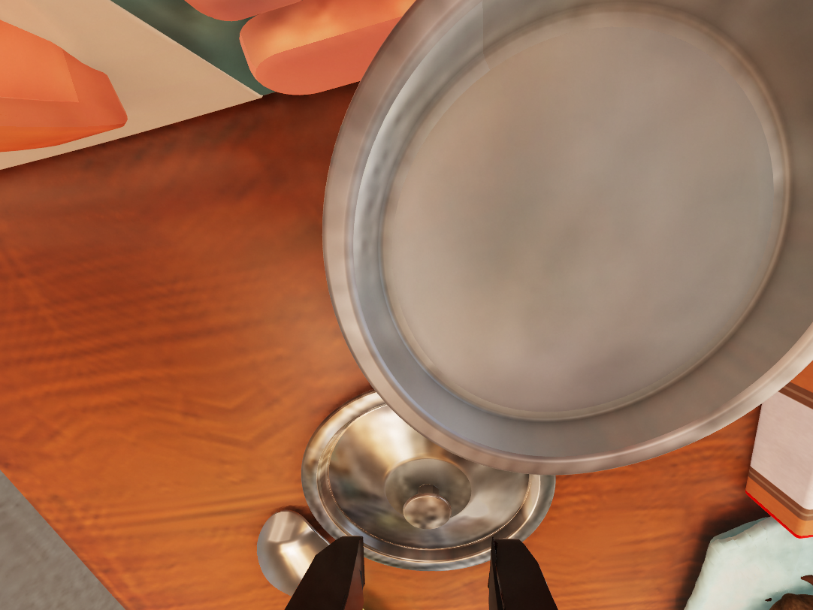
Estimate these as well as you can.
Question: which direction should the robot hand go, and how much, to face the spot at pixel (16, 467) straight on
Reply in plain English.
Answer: 168 mm to the left and 9 mm up to line up with the spot at pixel (16, 467).

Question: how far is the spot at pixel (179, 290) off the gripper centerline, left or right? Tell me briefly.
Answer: Just about 79 mm to the left.

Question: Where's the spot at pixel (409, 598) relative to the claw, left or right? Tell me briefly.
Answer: Confirmed: left.

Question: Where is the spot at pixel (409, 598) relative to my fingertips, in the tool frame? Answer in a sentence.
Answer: In the gripper's own frame, the offset from the fingertips to the spot at pixel (409, 598) is 12 mm to the left, 78 mm down and 28 mm forward.

